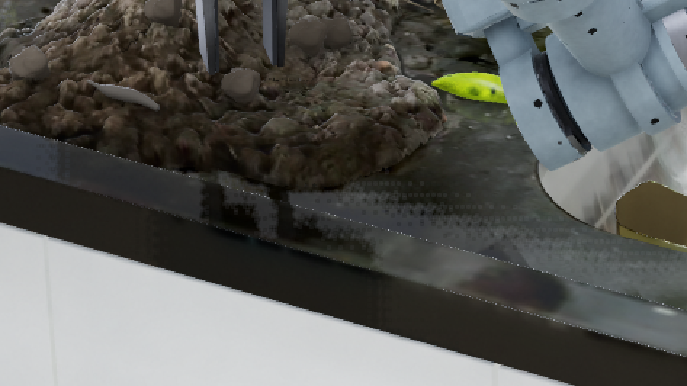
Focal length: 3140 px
[request] Estimate how far from the lens the point at x=490, y=83 is. Measure in m. Digits only.
[reply] 1.94
[request] Let me know the depth of the point at x=525, y=219. Measure in m. Digits only.
[reply] 1.83
[request] For this image, determine the depth of the point at x=47, y=176. Measure in m. Digits only.
[reply] 1.84
[request] distance camera the point at x=661, y=362
Measure in m. Digits only.
[reply] 1.69
[request] What distance separates the point at x=288, y=238 from the camera, in m? Digits only.
[reply] 1.78
[request] Estimate depth: the point at x=519, y=234. Measure in m. Digits only.
[reply] 1.82
[request] Tell me the distance between the point at x=661, y=362 and the point at x=288, y=238. Measure in m. Digits only.
[reply] 0.23
